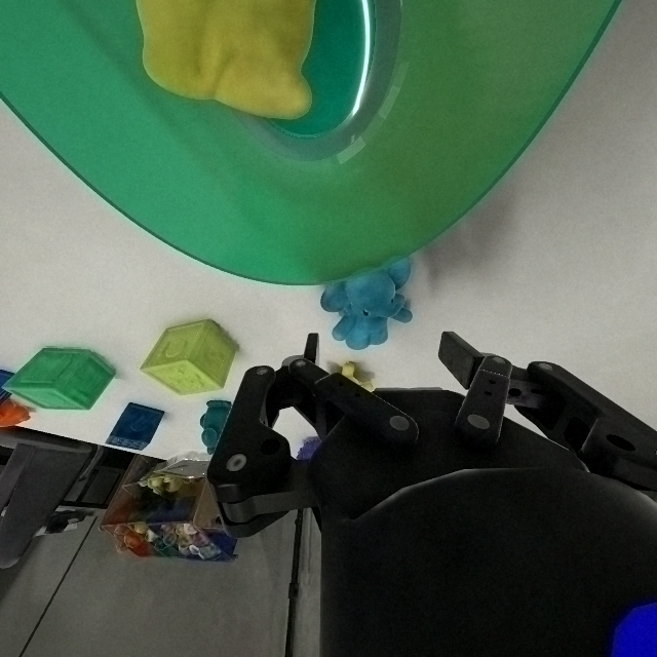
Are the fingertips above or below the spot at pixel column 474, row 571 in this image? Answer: Above.
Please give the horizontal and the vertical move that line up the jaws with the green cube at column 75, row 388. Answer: 32.6 cm left / 9.5 cm down.
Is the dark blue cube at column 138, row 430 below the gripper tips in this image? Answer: Yes.
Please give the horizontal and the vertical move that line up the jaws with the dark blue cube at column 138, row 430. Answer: 34.3 cm left / 22.5 cm down.
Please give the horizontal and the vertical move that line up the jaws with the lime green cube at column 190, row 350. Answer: 16.2 cm left / 2.9 cm down.
